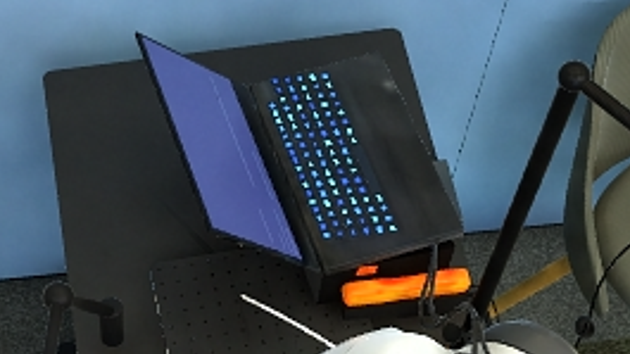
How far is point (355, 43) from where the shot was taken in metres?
2.46

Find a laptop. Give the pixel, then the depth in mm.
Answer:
[402, 207], 2110 mm

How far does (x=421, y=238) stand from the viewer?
6.822 ft

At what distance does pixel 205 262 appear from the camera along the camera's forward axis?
217.5cm

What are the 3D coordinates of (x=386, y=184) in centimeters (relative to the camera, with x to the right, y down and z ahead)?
(10.7, 1.1, 213.5)

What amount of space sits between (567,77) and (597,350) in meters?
1.60

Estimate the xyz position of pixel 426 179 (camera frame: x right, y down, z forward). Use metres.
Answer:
(0.167, 0.003, 2.138)

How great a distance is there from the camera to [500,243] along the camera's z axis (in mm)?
1823

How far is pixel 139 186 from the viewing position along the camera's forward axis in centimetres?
225.9

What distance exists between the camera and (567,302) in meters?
3.09

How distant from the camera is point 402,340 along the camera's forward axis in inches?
54.71

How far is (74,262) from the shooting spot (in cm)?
217.0
